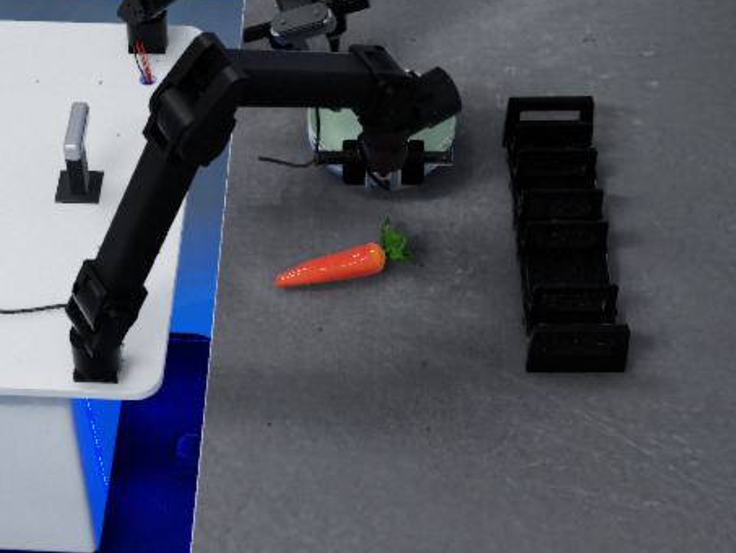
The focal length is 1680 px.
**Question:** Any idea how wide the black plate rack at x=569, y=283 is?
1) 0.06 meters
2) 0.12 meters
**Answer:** 2)

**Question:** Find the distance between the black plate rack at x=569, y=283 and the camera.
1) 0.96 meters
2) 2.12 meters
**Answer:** 2)

